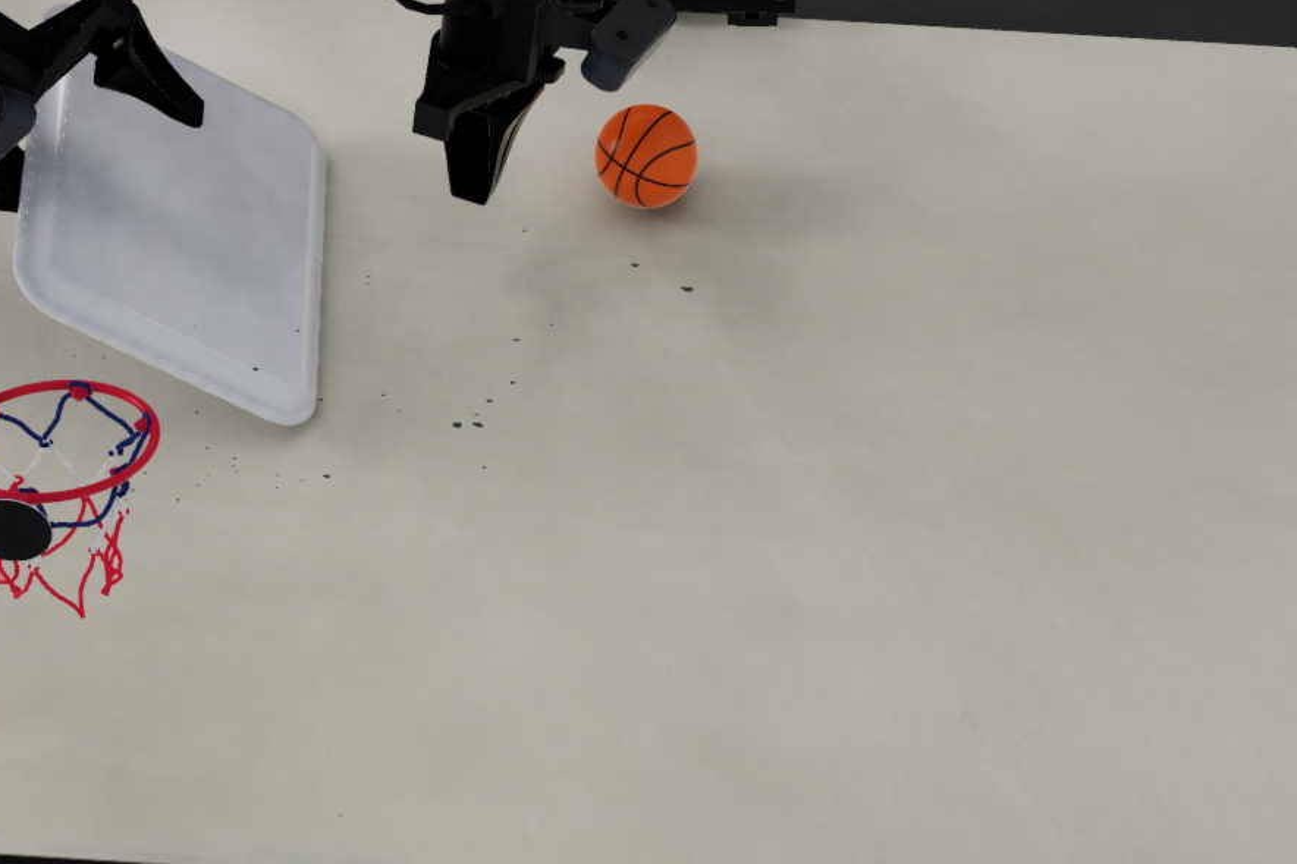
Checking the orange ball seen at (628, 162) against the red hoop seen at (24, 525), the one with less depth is the red hoop.
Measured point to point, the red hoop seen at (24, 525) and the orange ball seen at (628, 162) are 0.6 m apart.
